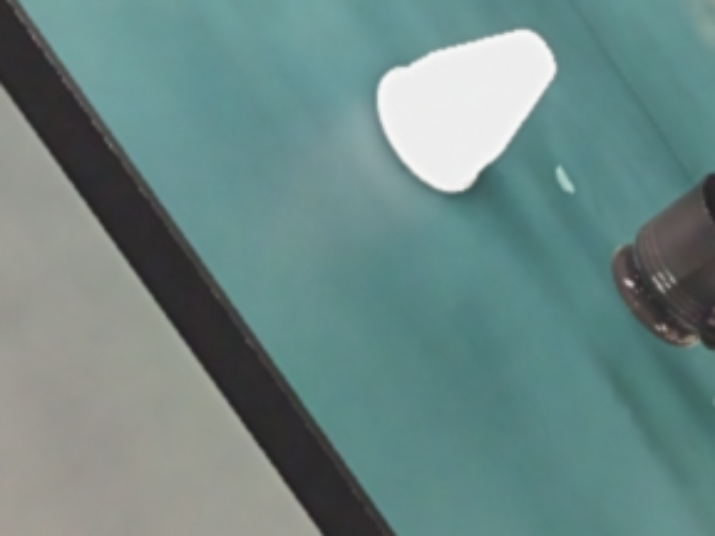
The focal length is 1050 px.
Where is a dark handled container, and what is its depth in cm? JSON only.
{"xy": [666, 269], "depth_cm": 55.4}
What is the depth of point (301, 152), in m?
0.53
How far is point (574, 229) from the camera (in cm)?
66.6
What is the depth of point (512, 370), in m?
0.57
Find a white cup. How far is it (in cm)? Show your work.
Position in the image: (492, 93)
Endpoints: (392, 145), (553, 76)
Apparent span = √((553 - 392)² + (145 - 76)²) = 175 px
True span ≈ 9.0 cm
Depth = focal length · true span / apparent span = 1050 · 9.0 / 175 = 54.0 cm
